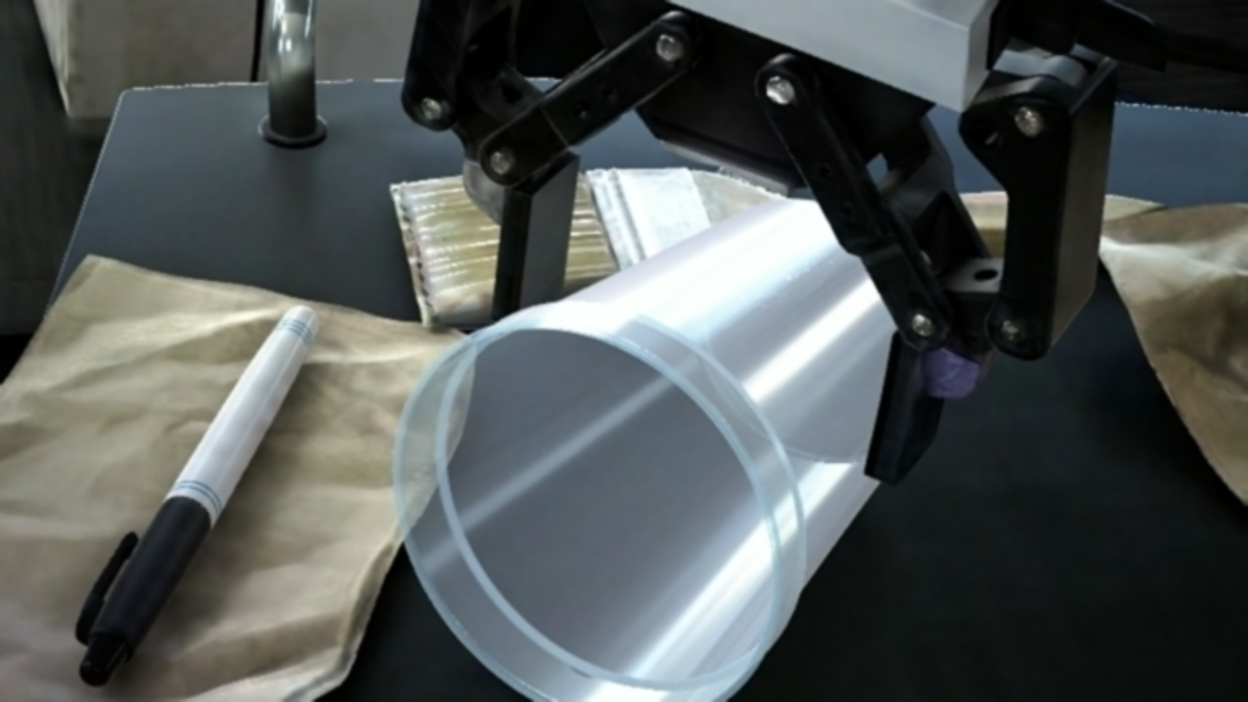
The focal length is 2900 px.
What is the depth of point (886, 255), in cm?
58.2
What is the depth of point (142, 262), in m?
0.737
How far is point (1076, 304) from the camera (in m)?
0.584
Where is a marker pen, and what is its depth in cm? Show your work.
Pixel: (264, 400)
Edges: (227, 399), (270, 424)
Size in the image = √((270 − 227)² + (424 − 399)²) = 50 px
Real size ≈ 1.1 cm
Depth = focal length × real size ÷ size in the image = 2900 × 1.1 ÷ 50 = 63.8 cm
